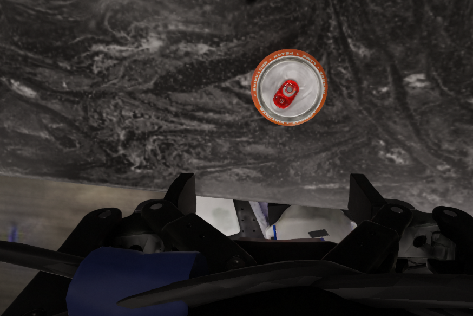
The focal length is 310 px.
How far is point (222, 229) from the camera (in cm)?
70.4
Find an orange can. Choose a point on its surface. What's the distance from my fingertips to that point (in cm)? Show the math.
Where the fingertips would meet: at (272, 182), depth ≈ 18.6 cm
Orange can: at (274, 84), depth ≈ 25.3 cm
Forward = object depth − fingertip depth = 25.3 − 18.6 = 6.7 cm
Right of the fingertips ≈ 0.5 cm
Down from the fingertips ≈ -6.7 cm
Total distance = √(forward² + right² + down²) = √(6.7² + 0.5² + (-6.7)²) = 9.5 cm
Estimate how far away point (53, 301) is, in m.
0.080
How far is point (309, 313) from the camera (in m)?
0.046
